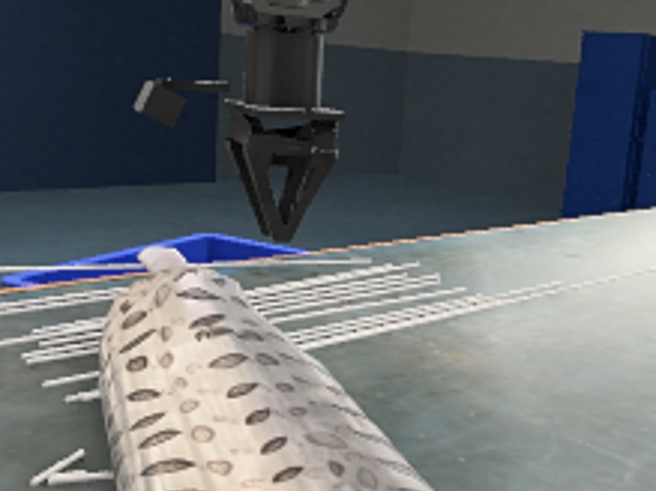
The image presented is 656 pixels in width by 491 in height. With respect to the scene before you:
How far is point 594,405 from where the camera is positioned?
1.393 ft

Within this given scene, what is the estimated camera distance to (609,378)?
464 millimetres

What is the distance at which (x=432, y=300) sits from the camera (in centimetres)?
60.2

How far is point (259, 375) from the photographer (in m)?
0.366

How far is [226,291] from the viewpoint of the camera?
0.427 meters

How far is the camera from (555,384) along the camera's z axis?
45.1 cm
